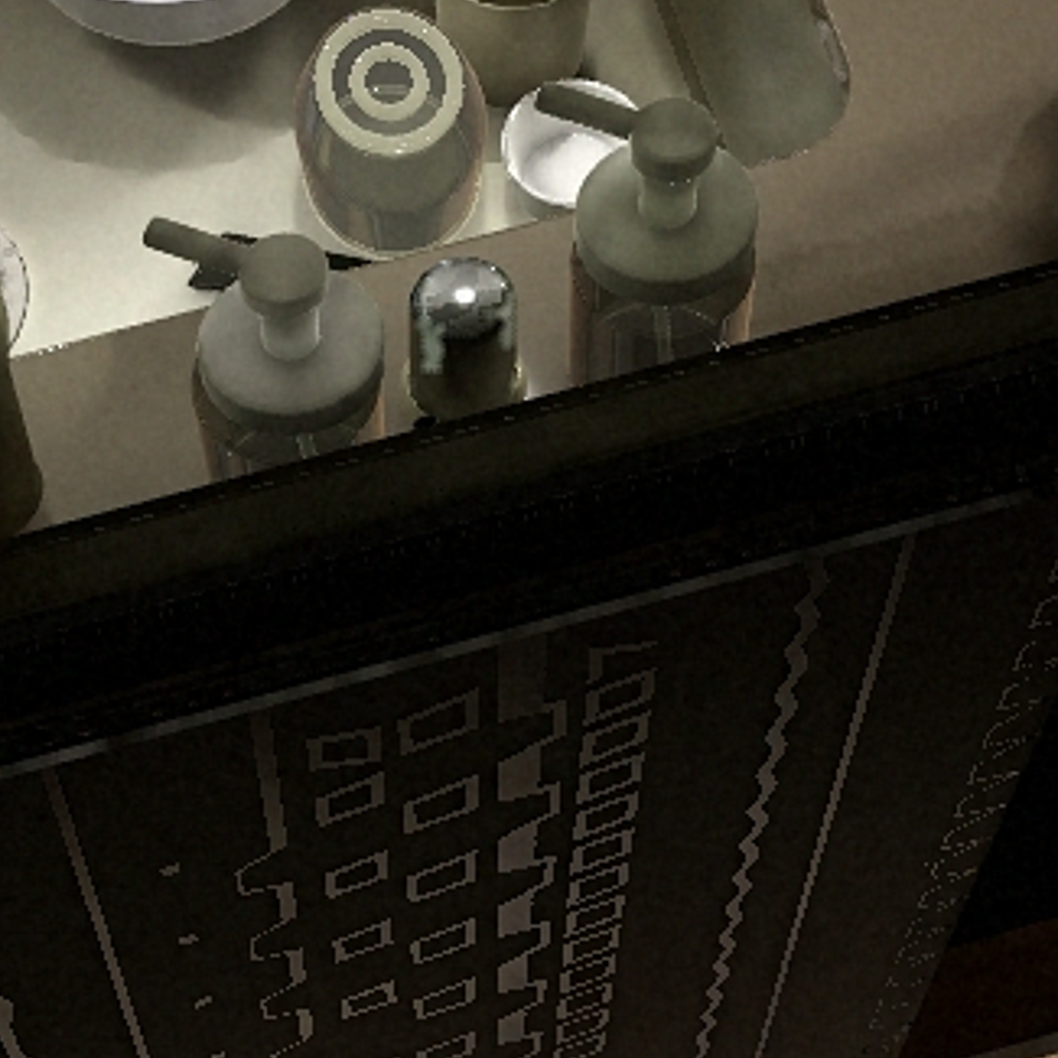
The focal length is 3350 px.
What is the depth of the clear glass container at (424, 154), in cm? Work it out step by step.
Real size ≈ 8.3 cm
Edge pixels: (298, 149), (484, 112)
Size in the image = sqrt((484 - 298)^2 + (149 - 112)^2) = 190 px
Distance = focal length * real size / size in the image = 3350 * 8.3 / 190 = 146.3 cm
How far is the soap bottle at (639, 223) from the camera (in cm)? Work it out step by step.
Real size ≈ 6.2 cm
Edge pixels: (572, 232), (757, 210)
Size in the image = sqrt((757 - 572)^2 + (232 - 210)^2) = 186 px
Distance = focal length * real size / size in the image = 3350 * 6.2 / 186 = 111.7 cm
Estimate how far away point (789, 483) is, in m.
1.169
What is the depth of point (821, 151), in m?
1.254
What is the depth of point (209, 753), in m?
1.237
